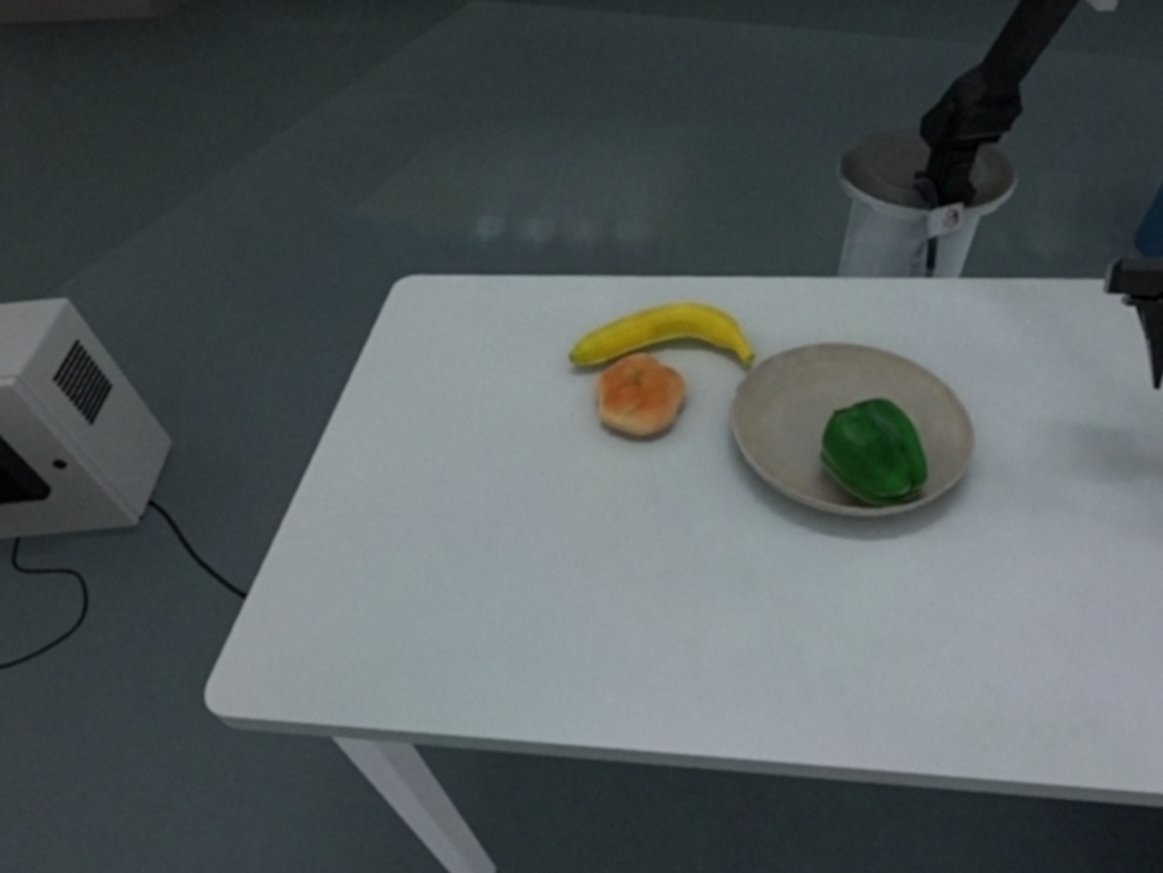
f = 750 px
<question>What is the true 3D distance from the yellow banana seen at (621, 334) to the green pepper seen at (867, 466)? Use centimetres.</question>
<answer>Around 30.0 centimetres.</answer>
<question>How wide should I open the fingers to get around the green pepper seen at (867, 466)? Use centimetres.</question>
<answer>Around 9.9 centimetres.</answer>
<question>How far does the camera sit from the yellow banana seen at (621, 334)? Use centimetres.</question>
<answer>Around 78.7 centimetres.</answer>
